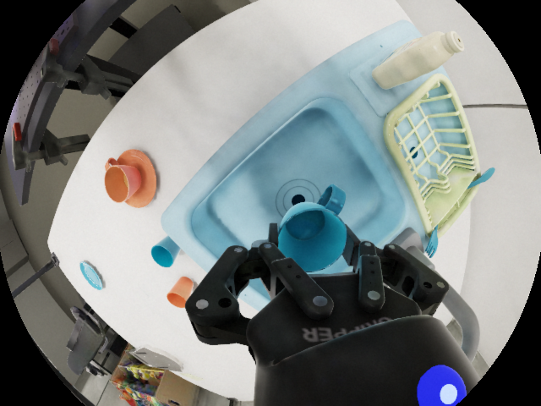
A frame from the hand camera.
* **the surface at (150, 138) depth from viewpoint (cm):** 24.1
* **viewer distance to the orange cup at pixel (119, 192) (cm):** 24.1
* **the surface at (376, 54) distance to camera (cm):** 12.4
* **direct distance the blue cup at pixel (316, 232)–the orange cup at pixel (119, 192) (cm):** 30.2
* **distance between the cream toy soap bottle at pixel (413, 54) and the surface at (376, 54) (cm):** 7.0
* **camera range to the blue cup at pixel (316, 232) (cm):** 18.6
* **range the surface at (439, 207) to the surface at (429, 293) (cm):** 19.2
